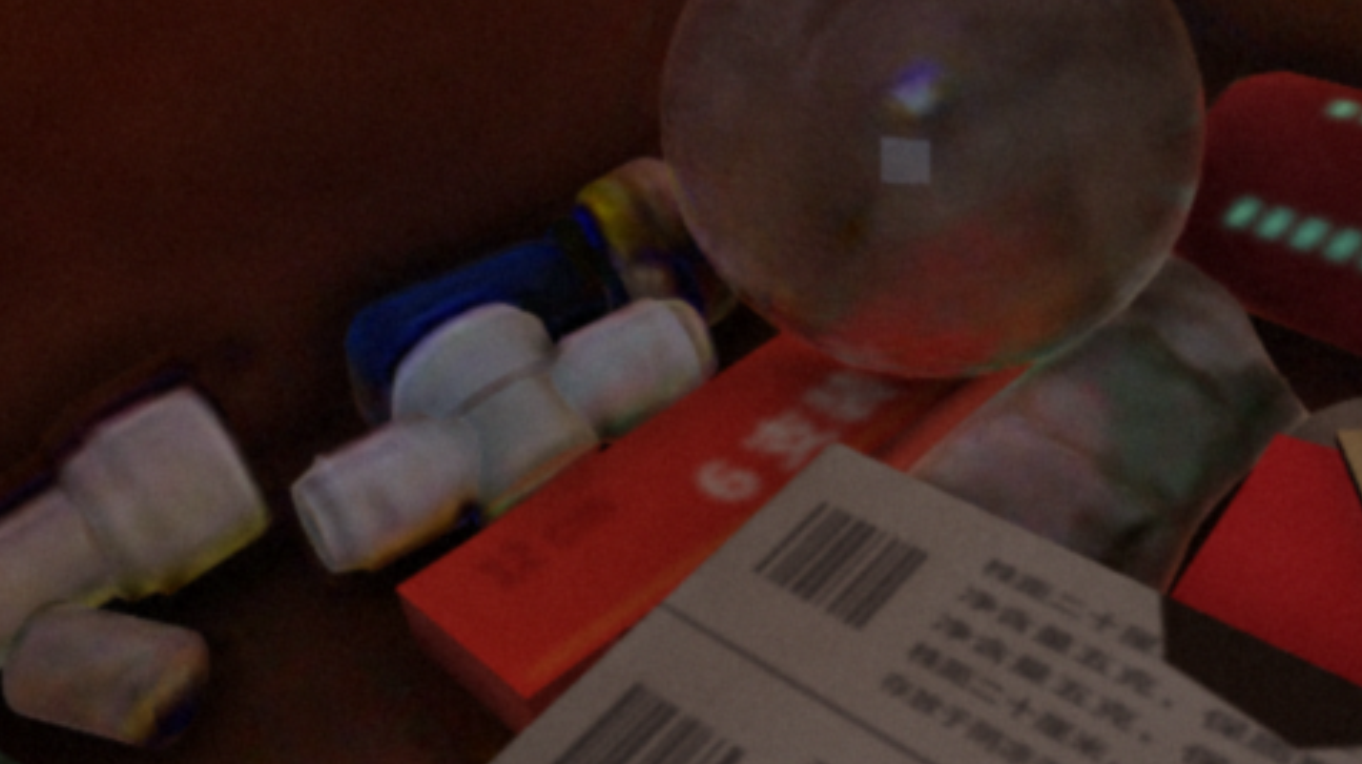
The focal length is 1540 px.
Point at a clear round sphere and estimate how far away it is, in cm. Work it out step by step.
Pixel: (856, 184)
Opposite edges: (660, 118), (1203, 118)
Size in the image = 1203 - 660 = 543 px
Physical size ≈ 5.9 cm
Depth = focal length · physical size / size in the image = 1540 · 5.9 / 543 = 16.7 cm
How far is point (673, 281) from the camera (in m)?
0.20
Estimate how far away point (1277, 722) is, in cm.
12.4
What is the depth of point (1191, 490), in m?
0.17
